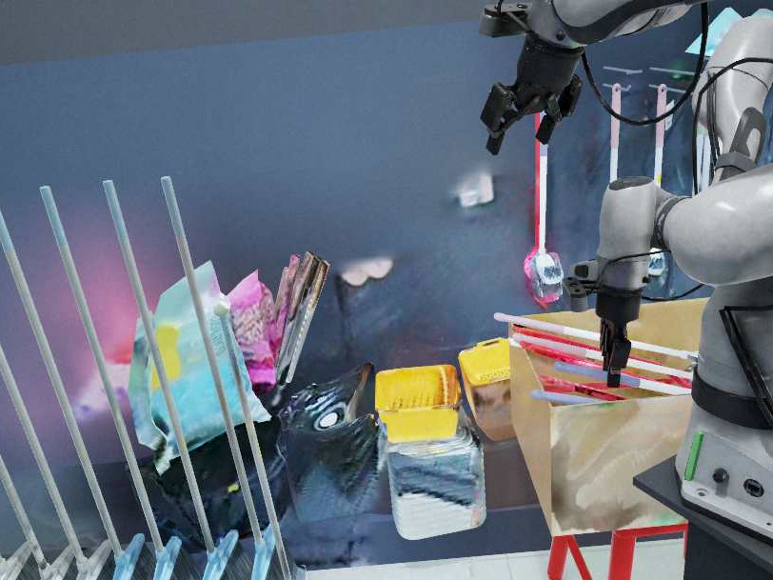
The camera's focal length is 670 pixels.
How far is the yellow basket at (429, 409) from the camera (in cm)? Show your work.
Actual size ≈ 21.7 cm
Edges: (375, 407), (462, 399)
Size in pixels = √((462 - 375)² + (407 - 399)²) = 87 px
Depth = focal length · actual size / size in pixels = 670 · 21.7 / 87 = 167.1 cm
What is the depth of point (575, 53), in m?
0.83
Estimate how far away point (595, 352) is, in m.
1.37
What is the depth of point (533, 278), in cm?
177.4
